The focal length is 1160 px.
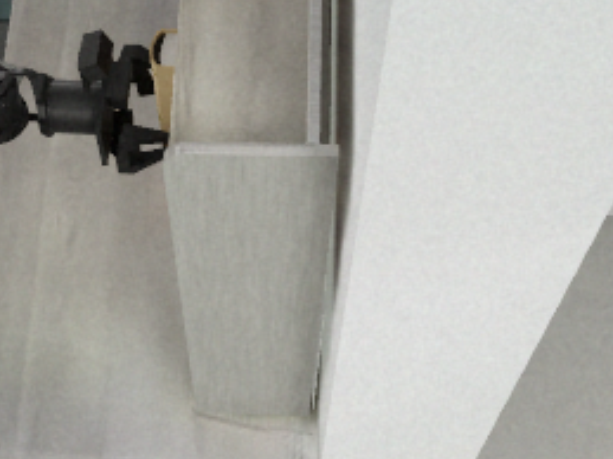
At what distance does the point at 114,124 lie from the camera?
4.078ft

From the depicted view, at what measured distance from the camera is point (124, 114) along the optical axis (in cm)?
124.7

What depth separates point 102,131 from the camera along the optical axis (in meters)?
1.199

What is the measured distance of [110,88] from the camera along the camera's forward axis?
1209 mm

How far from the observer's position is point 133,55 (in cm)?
123.0

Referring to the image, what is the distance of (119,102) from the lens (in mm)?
1210
